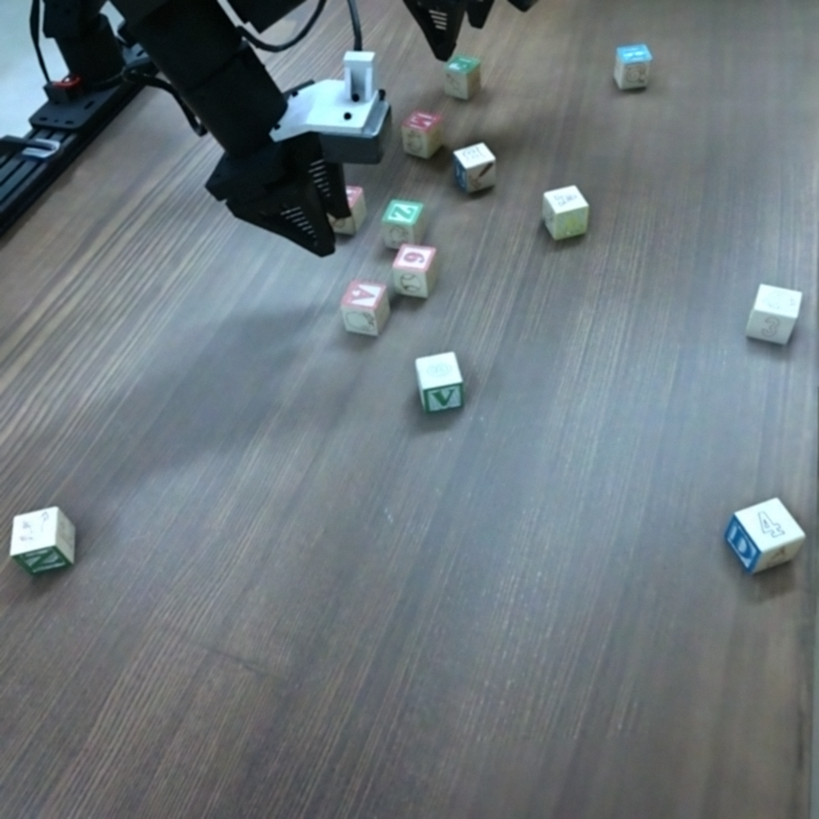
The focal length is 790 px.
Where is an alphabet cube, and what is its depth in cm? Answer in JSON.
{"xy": [429, 136], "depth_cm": 77.8}
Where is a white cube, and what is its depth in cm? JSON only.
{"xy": [472, 175], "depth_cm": 73.7}
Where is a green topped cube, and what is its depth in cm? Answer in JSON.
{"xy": [404, 226], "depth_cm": 68.9}
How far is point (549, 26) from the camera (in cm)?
93.4
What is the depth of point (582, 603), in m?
0.489
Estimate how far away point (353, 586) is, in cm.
51.1
